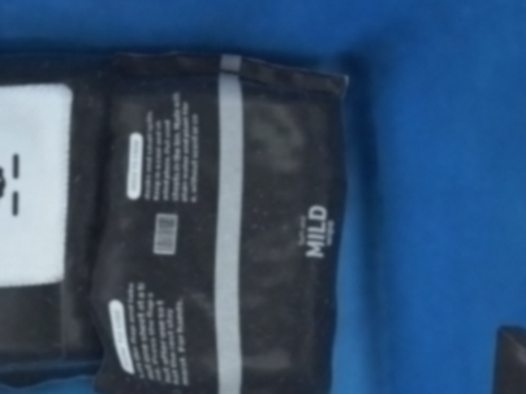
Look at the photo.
### offset fingertips→the spot at [456, 94], gripper frame, all three axes
Measure in cm. Roughly is fine. Positive means right and up and forward.
[+7, +4, +6]

### Where does the spot at [354, 328] sit, left or right, with respect to the gripper?
right

### Fingertips: closer than 10 centimetres to the black packet seen at [238, 273]? (yes/no)
yes

### remaining gripper advance to the spot at [354, 328]? Measure in cm. Roughly is fine.
9

